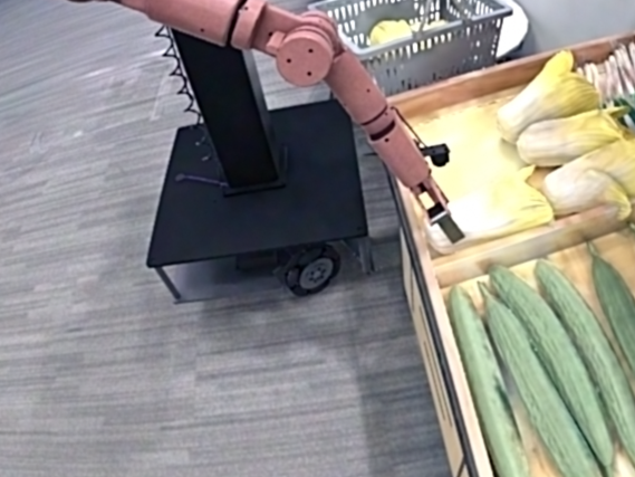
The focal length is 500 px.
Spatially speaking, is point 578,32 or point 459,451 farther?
point 578,32

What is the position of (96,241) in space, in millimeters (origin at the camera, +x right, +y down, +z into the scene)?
(-836, 17, 1775)

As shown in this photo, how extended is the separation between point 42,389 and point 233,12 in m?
1.409

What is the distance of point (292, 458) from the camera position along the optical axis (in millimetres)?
1165

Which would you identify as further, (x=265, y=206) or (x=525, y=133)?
(x=265, y=206)

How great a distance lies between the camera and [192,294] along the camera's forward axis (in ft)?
4.447

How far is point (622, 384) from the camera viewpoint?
495mm

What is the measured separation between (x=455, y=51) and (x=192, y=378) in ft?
3.564

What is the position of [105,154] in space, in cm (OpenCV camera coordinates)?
(-96.9, -36.9, 212.5)

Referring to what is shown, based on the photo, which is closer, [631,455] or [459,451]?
[631,455]

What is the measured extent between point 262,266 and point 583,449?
101.6cm

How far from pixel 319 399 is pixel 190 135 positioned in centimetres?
89.0

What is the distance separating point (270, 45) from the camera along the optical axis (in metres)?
0.470

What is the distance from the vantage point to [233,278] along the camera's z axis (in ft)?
4.480

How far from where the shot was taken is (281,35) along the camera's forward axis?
49.8 cm

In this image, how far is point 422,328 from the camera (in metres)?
1.087

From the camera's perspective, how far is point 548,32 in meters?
1.498
